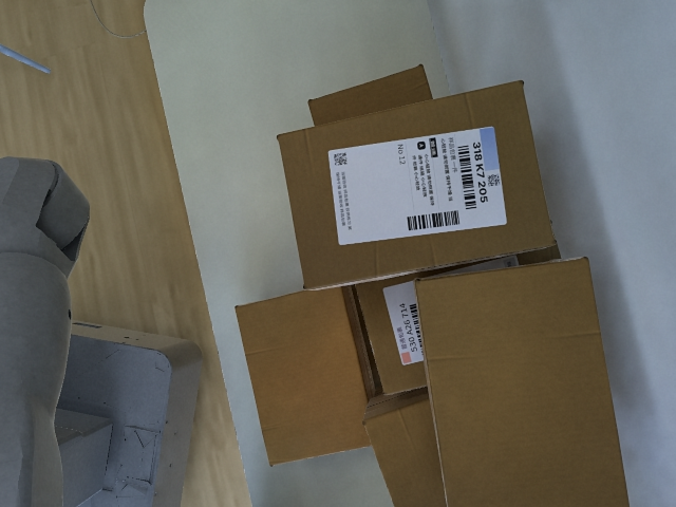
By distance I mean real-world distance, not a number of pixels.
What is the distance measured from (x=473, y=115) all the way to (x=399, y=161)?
66mm

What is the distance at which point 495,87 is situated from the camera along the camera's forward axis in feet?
1.371

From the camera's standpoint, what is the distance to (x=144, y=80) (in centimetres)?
156.7

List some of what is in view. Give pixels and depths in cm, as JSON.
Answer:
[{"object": "brown cardboard parcel", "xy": [383, 169], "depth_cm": 42.6}]

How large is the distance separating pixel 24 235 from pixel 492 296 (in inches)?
17.72

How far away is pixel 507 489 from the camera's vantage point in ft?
1.331

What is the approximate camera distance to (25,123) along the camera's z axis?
1.612 metres

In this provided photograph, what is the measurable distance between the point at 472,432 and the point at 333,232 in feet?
0.610

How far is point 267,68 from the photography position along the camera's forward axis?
75.5 centimetres

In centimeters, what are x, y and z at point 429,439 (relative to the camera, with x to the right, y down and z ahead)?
(8.7, 17.7, 51.5)

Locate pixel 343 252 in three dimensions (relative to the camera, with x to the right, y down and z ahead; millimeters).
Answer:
(5, 0, 428)

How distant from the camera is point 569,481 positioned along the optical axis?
1.312ft

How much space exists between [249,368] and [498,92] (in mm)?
410

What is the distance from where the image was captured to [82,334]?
132.0 cm

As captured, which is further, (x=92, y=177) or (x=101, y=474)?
(x=92, y=177)

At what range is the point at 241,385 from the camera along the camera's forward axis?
2.441 feet

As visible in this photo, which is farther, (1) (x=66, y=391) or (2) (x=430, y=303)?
(1) (x=66, y=391)

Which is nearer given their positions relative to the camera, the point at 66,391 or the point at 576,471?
the point at 576,471
